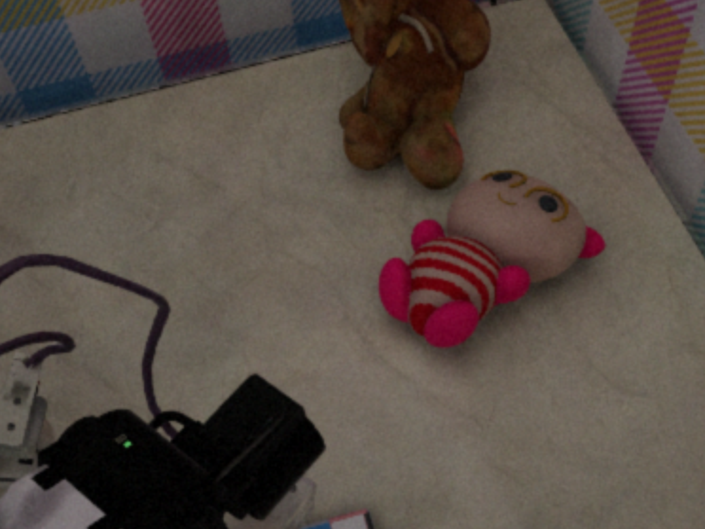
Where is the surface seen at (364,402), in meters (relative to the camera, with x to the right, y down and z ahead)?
(0.011, 0.126, 0.840)

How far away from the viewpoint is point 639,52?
3.139ft

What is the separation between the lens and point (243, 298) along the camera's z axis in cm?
91.8

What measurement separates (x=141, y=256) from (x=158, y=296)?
47.3 centimetres

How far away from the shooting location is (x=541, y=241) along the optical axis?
0.840 metres

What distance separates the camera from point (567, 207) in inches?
33.52

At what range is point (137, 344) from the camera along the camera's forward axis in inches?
35.26

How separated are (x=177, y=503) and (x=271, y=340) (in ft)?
1.562

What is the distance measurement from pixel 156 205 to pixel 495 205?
369 mm

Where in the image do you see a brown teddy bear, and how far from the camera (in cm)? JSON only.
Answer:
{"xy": [381, 8], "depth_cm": 92.9}

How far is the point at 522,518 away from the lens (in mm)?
767

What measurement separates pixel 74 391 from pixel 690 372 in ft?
1.863

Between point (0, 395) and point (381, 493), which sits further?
point (381, 493)

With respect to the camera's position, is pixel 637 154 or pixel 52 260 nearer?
pixel 52 260

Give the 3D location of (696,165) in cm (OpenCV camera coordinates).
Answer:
(32.9, -9.3, 90.0)

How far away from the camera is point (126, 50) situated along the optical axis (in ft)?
3.727

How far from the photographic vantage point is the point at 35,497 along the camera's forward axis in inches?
15.72
